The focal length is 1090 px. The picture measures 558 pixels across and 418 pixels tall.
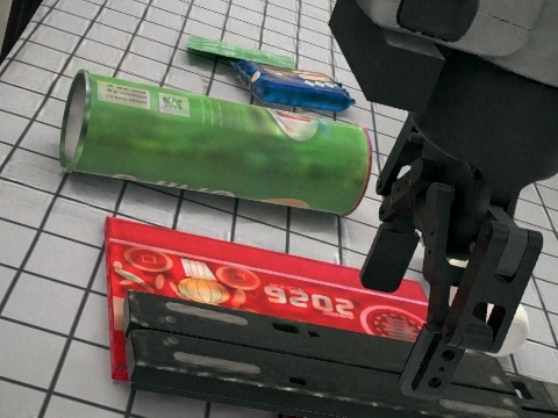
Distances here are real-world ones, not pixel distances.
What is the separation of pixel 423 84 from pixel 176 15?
641 mm

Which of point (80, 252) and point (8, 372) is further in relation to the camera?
point (80, 252)

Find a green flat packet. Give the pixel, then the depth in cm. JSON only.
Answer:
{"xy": [212, 48], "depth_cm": 95.5}

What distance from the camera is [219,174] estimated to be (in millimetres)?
707

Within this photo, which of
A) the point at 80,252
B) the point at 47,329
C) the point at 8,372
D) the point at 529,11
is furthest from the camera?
the point at 80,252

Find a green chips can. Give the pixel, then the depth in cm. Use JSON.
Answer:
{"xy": [213, 159], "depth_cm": 70.0}

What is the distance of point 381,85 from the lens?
0.438 meters

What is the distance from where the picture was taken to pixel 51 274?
0.596 metres

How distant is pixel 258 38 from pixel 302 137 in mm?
365

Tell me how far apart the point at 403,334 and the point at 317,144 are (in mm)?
154

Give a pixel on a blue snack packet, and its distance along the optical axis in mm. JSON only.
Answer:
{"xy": [271, 83], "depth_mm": 913}

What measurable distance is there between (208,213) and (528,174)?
286 millimetres

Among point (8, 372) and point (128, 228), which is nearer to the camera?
point (8, 372)

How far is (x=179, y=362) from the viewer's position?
20.37 inches

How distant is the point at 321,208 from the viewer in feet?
2.467

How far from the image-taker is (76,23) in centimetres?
94.1

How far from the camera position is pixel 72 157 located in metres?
0.675

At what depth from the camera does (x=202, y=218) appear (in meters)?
0.708

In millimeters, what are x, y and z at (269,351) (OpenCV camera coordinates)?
(-5, 73, 554)

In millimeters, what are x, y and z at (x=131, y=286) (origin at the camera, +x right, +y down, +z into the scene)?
(-80, 42, 592)
